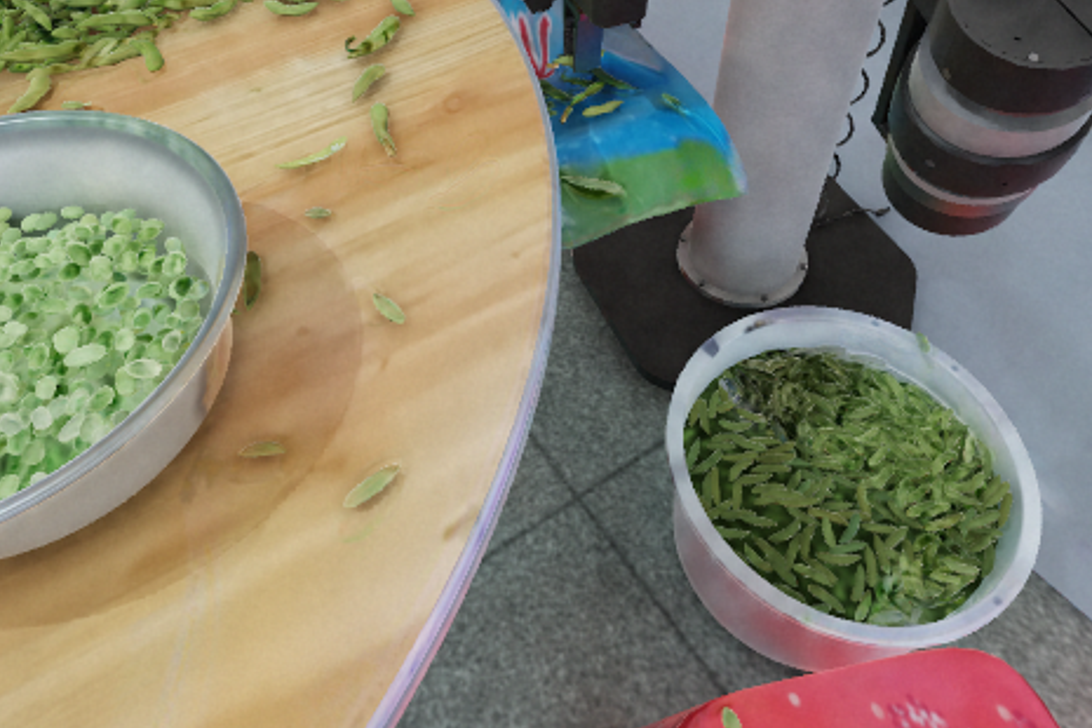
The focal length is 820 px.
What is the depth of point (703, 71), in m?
1.785
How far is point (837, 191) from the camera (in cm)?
148.0
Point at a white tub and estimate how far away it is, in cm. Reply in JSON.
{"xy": [729, 602], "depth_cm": 96.1}
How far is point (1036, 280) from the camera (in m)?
1.391
